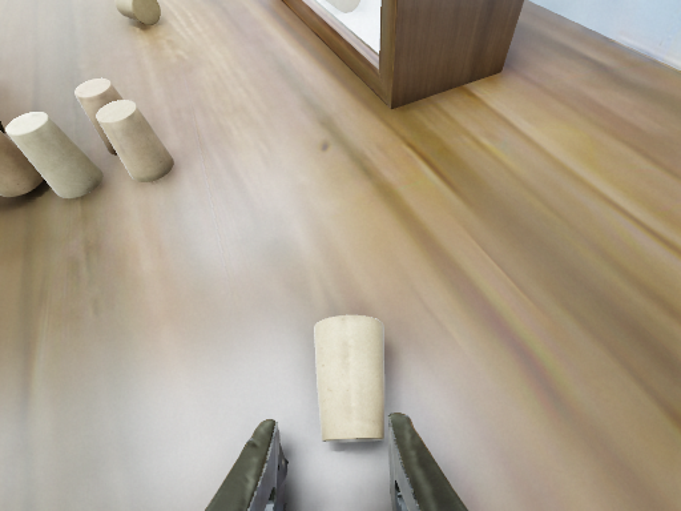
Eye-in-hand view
**Question:** Please tell me the depth of the tan cork at <341, 411> as seen from the camera. Use centimetres. Answer in JSON.
**Answer:** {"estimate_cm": 8.7}

**Question:** distance from camera to the pale cork at <65, 155>? Use centimetres. Answer in JSON.
**Answer:** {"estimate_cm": 14.9}

**Question:** Does the surface at <135, 127> fall at a range of less than 7 cm from the camera? Answer in JSON.
**Answer:** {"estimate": false}

**Question:** Of the surface at <189, 494> and the surface at <79, 89>, which is a longer way from the camera? Answer in JSON.
**Answer:** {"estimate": "surface at <79, 89>"}

**Question:** Straight-line distance, the tan cork at <341, 411> to the surface at <225, 274>? Use centimetres. Answer in JSON.
**Answer:** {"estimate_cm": 7.0}

**Question:** At what distance from the camera does the surface at <333, 457> appear? Use centimetres. Answer in JSON.
**Answer:** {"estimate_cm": 9.6}

**Question:** From the camera's point of view, is the surface at <27, 224> or the surface at <225, 274> farther away? Answer in JSON.
**Answer:** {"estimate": "surface at <27, 224>"}

**Question:** how far apart the surface at <140, 375> and the pale cork at <65, 155>
Use centimetres. Answer in JSON.
**Answer:** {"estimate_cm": 10.4}

